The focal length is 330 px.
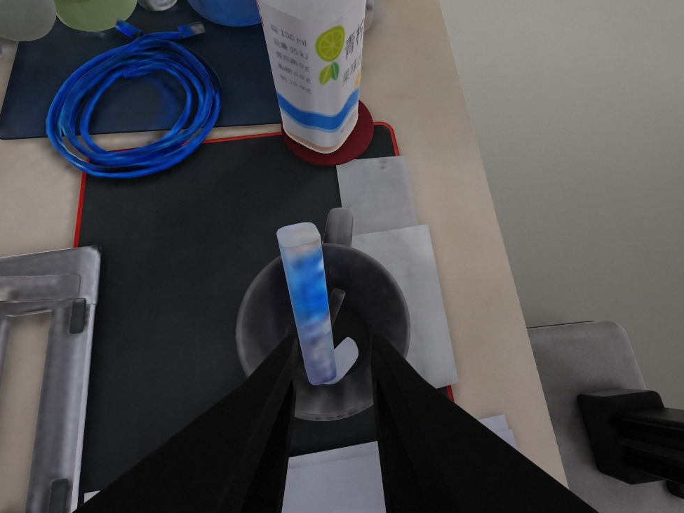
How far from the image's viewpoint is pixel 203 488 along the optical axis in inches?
1.79

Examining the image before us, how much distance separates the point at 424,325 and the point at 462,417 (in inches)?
7.86

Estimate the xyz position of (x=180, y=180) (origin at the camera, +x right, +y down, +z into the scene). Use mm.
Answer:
(-143, -68, 296)

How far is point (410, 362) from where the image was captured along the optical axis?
9.75 inches

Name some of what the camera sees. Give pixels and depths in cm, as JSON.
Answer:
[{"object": "small white napkin", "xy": [376, 205], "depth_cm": 29.0}, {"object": "white plastic drink bottle", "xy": [323, 112], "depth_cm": 24.9}, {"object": "blue cable coil", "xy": [63, 101], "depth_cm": 31.3}]

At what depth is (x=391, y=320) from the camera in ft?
0.61

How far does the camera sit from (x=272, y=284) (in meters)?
0.18

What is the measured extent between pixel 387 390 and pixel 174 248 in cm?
24.7

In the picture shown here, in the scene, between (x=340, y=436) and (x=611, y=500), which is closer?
(x=340, y=436)

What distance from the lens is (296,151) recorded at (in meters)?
0.30

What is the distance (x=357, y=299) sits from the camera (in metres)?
0.23

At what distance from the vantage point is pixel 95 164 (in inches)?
11.78

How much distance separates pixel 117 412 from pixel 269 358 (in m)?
0.22

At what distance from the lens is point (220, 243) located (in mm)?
278

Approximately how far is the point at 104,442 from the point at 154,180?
8.12 inches

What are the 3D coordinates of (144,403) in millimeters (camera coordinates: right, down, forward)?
(-142, 105, 238)

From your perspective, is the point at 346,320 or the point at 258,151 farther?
the point at 258,151

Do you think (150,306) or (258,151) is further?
(258,151)
